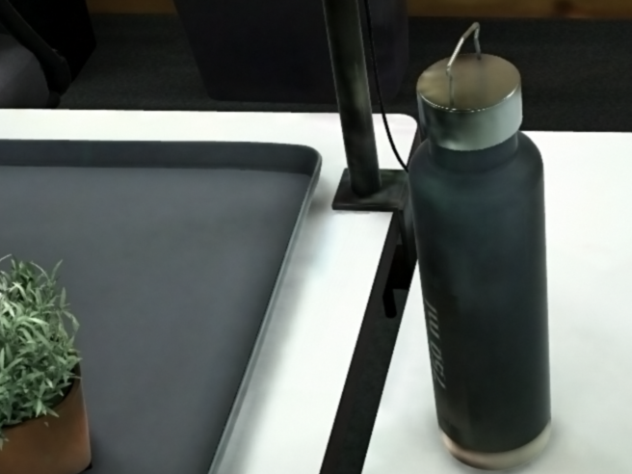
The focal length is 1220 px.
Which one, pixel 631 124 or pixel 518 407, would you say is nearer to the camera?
pixel 518 407

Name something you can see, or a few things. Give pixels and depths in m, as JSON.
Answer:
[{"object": "black bottle", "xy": [481, 335], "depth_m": 0.670}, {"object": "potted plant", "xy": [39, 393], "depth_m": 0.704}]

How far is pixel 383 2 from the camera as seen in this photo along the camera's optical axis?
7.356ft

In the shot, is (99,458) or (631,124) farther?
(631,124)

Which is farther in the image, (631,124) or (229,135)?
(631,124)

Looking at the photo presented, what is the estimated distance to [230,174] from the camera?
1.007 meters

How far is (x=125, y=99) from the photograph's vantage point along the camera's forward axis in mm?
2549

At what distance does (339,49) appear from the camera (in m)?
0.868

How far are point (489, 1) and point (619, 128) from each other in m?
0.487

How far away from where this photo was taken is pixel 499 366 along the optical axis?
2.250ft

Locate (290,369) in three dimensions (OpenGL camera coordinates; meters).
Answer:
(-0.017, -0.090, -0.832)

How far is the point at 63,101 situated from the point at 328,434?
192.2 centimetres

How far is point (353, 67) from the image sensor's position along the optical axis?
878 mm

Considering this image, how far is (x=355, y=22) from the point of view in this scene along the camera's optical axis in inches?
33.77

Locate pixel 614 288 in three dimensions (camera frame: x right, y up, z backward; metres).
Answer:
(0.210, -0.036, -0.856)

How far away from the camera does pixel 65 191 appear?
102.5cm

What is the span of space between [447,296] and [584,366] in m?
0.188

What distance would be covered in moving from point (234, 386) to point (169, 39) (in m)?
1.984
